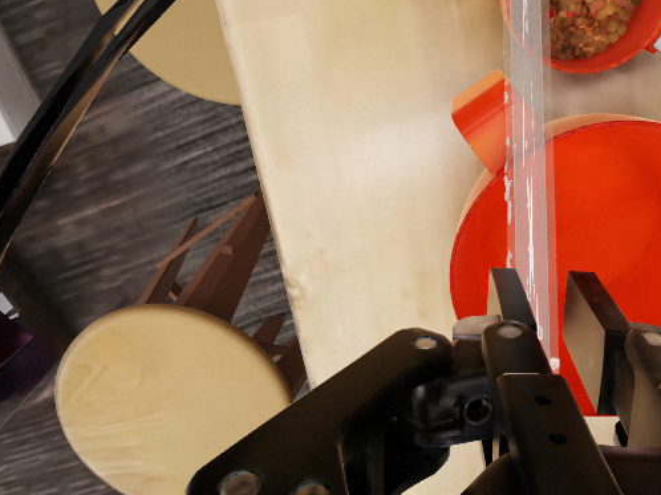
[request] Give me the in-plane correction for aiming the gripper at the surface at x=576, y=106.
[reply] Go 46 mm to the right and 42 mm up.
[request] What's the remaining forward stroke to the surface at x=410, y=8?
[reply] Close to 150 mm.
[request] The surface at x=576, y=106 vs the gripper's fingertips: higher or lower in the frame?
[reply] The surface at x=576, y=106 is higher in the frame.
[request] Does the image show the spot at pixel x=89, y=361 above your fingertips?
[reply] No.
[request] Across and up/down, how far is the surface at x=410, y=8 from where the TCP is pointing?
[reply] That's 42 mm to the left and 92 mm up.
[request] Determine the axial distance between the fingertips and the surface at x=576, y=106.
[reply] 153 mm in the pointing direction.
